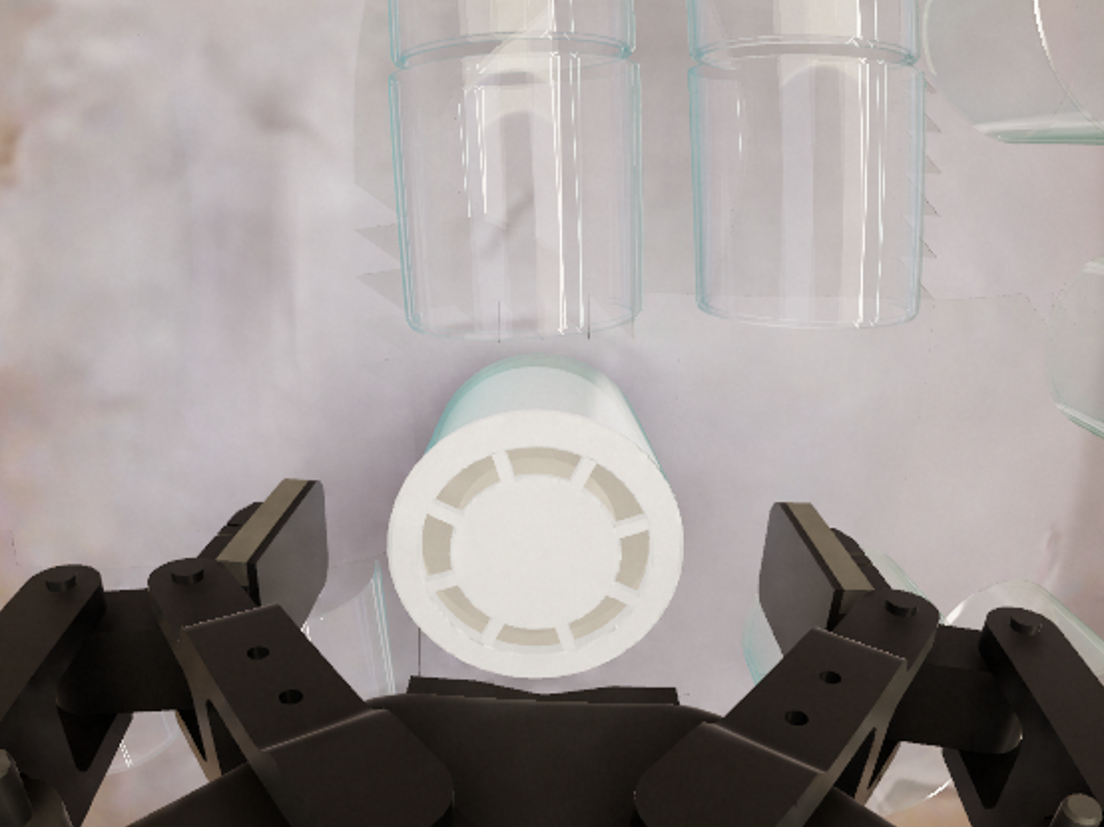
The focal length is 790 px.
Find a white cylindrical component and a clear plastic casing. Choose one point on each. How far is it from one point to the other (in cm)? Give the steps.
White cylindrical component: at (558, 523), depth ≈ 14.8 cm
Clear plastic casing: at (969, 18), depth ≈ 14.8 cm
Gap across the image ≈ 14.4 cm
Depth gap = 14.8 − 14.8 = 0.0 cm
Straight-line distance = √(gap across the image² + depth gap²) = √(14.4² + 0.0²) = 14.4 cm
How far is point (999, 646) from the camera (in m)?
0.09
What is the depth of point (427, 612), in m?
0.15
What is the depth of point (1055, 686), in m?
0.08
